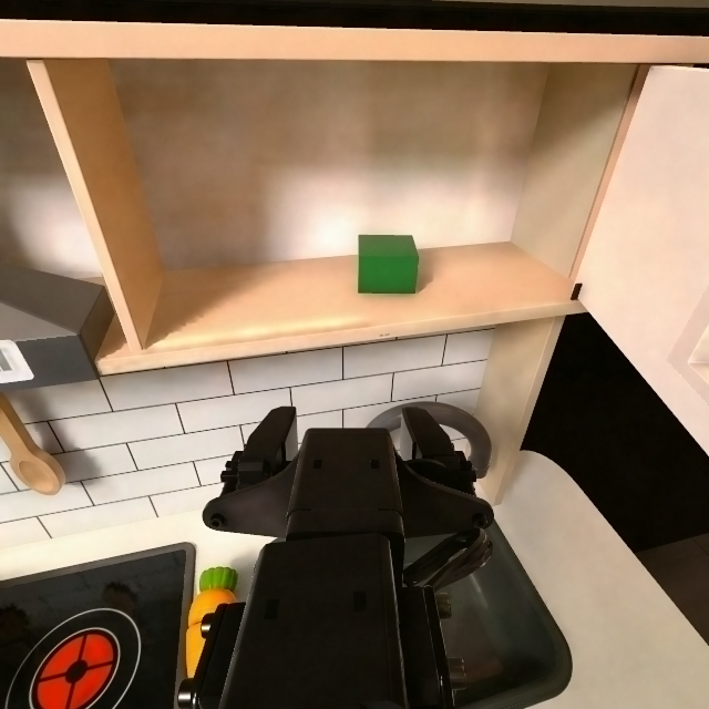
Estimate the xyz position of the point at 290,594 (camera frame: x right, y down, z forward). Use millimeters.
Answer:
(-12, 44, 77)

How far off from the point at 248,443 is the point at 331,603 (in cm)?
9.8

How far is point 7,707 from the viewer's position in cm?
30.4

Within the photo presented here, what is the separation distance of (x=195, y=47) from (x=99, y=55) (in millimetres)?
33

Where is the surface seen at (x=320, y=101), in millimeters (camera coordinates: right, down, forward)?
(-21, -159, 265)

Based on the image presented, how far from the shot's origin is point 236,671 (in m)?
0.07

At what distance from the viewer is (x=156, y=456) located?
15.33 inches

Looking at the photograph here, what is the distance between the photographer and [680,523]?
104.5 centimetres

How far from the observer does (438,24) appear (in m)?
0.90

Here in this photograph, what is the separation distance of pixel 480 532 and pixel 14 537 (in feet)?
1.57

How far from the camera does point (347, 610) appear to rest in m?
0.07

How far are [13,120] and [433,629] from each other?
0.31m

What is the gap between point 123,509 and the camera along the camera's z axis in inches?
16.39

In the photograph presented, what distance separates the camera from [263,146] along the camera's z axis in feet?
0.89

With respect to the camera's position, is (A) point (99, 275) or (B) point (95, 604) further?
(B) point (95, 604)

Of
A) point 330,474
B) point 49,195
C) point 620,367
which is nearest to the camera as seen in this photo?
point 330,474

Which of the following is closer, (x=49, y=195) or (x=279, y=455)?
(x=279, y=455)

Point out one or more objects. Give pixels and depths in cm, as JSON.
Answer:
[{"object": "green block", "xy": [386, 254], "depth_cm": 26.1}, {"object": "wooden spoon", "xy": [20, 445], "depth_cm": 31.9}]
